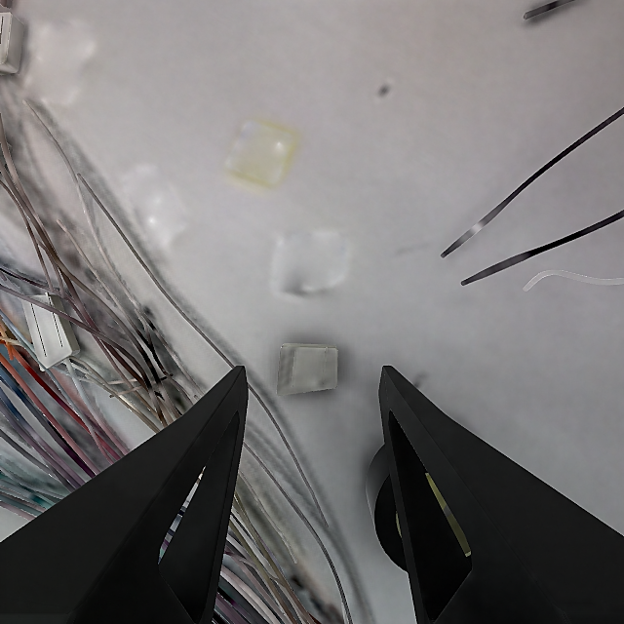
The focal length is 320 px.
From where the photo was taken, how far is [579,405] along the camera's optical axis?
0.487 feet

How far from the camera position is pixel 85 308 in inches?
5.71

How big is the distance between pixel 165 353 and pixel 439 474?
125 millimetres

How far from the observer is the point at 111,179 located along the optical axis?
0.14 meters

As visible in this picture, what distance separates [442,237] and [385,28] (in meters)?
0.09

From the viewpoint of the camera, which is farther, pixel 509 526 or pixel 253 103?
pixel 253 103

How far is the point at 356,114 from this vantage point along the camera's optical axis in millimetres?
140

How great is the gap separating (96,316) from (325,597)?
17.3cm

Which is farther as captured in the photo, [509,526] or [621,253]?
[621,253]

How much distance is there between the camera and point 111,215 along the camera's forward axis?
0.468 ft

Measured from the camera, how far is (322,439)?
0.15 m

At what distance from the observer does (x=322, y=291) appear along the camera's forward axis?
0.14 m

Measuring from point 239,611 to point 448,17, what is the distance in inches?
11.20

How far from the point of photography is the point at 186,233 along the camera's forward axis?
0.470 feet

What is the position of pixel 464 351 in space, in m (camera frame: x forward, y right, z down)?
(0.147, 0.071, 0.018)

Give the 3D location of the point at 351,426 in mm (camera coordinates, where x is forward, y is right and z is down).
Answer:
(149, 19, 54)
